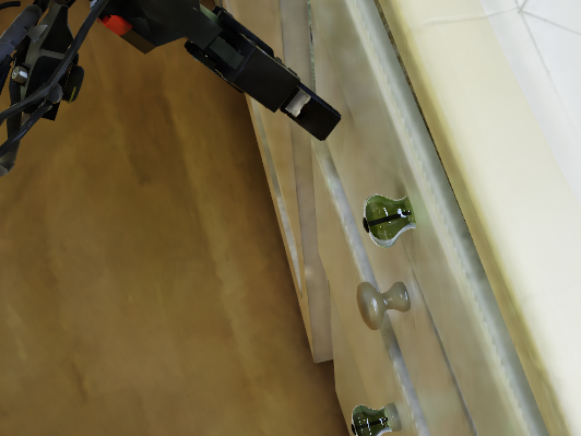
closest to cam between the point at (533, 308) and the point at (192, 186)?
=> The point at (533, 308).
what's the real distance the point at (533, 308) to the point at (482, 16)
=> 16 centimeters.
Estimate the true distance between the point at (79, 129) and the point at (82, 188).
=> 8 centimeters.
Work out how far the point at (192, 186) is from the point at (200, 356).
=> 21 centimeters.
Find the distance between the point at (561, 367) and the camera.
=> 63 centimeters.
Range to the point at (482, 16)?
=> 73 centimeters.
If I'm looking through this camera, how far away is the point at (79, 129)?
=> 180 centimeters.
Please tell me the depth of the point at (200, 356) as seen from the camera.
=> 164 centimeters.
